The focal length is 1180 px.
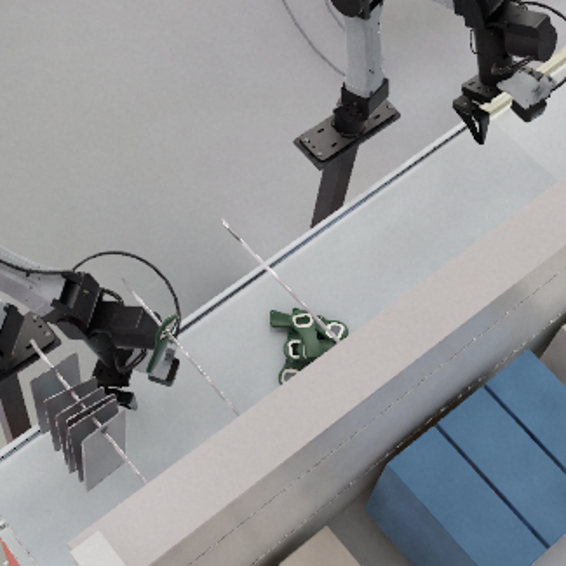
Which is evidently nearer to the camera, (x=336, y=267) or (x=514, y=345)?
(x=514, y=345)

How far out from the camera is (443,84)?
3.490 metres

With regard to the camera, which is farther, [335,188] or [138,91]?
[138,91]

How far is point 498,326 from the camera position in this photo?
164.1 cm

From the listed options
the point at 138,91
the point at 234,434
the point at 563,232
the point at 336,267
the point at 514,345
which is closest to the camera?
the point at 234,434

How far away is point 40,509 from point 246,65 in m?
1.882

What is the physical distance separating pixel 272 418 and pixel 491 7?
30.70 inches

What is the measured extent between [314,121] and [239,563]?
194.7 centimetres

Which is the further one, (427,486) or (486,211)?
(486,211)

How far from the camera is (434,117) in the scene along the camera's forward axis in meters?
3.431

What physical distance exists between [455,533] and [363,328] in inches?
17.80

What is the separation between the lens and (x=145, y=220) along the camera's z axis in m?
3.184

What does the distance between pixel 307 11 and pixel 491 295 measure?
7.553 feet

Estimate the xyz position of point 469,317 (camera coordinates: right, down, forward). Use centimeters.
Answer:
(22.5, 4.2, 142.3)

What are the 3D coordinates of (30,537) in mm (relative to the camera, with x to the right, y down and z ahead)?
(-399, 402, 1870)

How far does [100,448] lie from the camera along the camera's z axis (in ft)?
5.086

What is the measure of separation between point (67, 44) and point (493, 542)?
7.366 feet

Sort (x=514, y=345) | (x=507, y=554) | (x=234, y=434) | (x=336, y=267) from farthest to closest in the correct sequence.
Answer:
(x=336, y=267), (x=514, y=345), (x=507, y=554), (x=234, y=434)

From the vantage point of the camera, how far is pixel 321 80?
11.339ft

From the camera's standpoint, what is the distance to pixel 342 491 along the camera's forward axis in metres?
1.775

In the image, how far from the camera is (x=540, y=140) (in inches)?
91.39

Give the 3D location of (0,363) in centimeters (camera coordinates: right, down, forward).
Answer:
(-46.5, 13.2, 193.9)

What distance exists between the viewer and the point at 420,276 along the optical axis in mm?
2149
